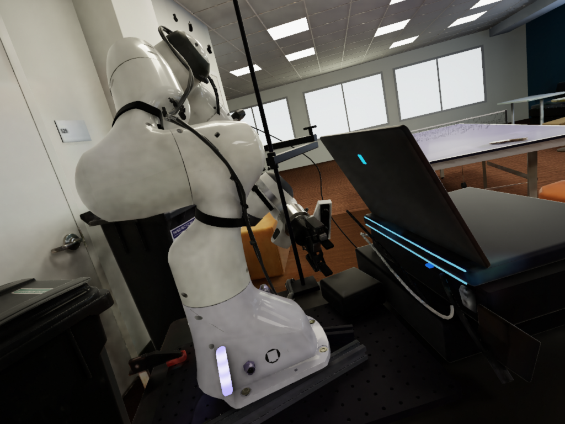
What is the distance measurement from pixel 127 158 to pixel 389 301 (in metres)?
0.57

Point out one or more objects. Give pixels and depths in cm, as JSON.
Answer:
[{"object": "small black box", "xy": [355, 301], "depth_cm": 62.3}, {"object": "clamp", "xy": [169, 356], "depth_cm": 61.7}]

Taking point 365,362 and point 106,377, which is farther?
point 106,377

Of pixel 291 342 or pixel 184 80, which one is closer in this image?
pixel 291 342

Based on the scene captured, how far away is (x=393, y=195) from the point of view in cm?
54.1

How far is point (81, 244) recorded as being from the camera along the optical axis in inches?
64.27

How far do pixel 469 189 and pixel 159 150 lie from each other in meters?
0.74

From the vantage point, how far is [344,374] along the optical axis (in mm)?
495

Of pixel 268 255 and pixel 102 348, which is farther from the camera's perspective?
pixel 268 255

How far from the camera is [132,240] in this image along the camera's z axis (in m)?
1.52

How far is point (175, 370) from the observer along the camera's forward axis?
59.6 cm

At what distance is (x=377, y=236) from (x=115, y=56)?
2.062ft

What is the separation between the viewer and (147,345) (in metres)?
1.98

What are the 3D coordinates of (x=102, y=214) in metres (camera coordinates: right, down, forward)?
(-0.221, 0.003, 0.379)

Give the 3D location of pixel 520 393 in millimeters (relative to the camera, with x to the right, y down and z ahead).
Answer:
(321, 244, 414)

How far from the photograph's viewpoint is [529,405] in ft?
1.30

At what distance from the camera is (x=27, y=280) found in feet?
3.38

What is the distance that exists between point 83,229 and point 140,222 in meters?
0.44
